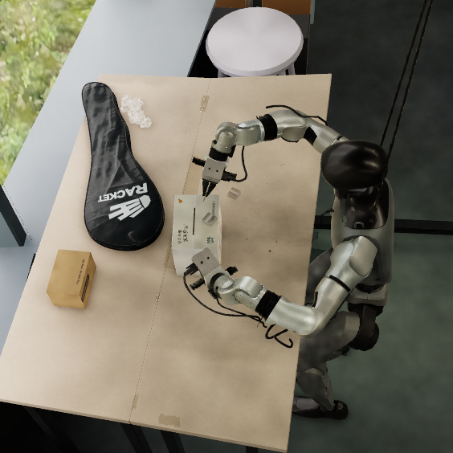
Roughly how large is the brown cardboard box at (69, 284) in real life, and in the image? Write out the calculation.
Actual size ≈ 15.8 cm
Endpoints: (64, 306), (78, 250)
Size in pixels = √((78 - 64)² + (306 - 250)²) = 58 px
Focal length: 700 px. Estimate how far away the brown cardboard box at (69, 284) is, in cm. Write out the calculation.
Depth = focal length × actual size / size in pixels = 700 × 15.8 / 58 = 190.7 cm
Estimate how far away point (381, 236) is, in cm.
159.6
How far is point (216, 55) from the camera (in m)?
2.843
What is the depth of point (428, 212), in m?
2.845
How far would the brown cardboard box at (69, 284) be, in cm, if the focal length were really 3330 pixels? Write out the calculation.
Depth = focal length × actual size / size in pixels = 3330 × 15.8 / 58 = 907.1 cm
